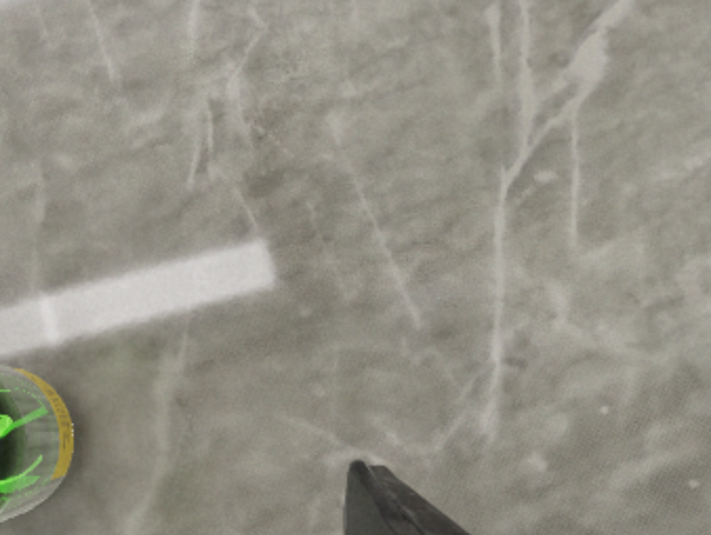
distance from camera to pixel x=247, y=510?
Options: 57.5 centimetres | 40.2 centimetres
40.2 centimetres
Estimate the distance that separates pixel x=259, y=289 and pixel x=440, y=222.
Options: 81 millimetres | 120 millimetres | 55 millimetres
81 millimetres
